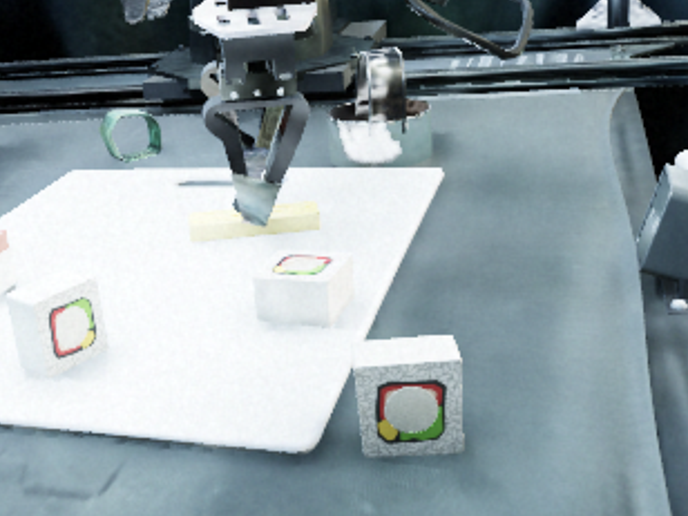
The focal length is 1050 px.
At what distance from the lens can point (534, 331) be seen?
485 millimetres

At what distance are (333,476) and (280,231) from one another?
24.7cm

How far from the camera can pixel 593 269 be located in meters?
0.549

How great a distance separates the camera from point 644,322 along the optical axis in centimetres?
49.1

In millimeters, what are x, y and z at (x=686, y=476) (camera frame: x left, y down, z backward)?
(-111, 73, -376)

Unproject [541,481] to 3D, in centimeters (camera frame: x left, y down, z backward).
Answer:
(-6.5, 7.6, -37.4)

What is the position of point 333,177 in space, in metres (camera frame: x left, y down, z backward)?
(0.008, -0.053, -0.708)

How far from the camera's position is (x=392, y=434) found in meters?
0.387

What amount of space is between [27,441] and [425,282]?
22.3 centimetres

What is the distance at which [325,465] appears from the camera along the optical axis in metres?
0.386

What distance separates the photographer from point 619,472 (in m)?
0.378

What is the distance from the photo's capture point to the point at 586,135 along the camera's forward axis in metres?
0.784

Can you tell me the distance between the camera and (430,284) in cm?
54.1

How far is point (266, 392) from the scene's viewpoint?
429mm
